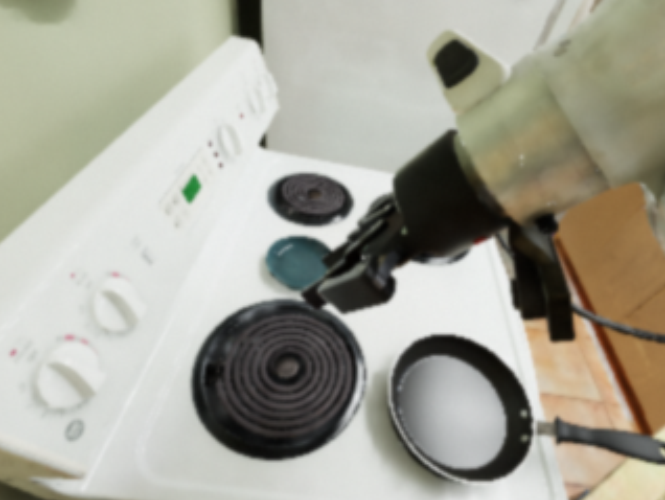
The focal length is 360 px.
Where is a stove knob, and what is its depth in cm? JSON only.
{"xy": [116, 312], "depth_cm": 33.9}
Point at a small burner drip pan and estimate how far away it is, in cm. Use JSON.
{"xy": [335, 216], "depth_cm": 76.9}
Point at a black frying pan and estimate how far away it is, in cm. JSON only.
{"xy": [498, 427], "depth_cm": 50.8}
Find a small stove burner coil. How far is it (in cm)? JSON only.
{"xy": [327, 193], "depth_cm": 81.4}
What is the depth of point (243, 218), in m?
0.724
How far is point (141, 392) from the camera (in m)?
0.466
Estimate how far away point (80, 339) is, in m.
0.314
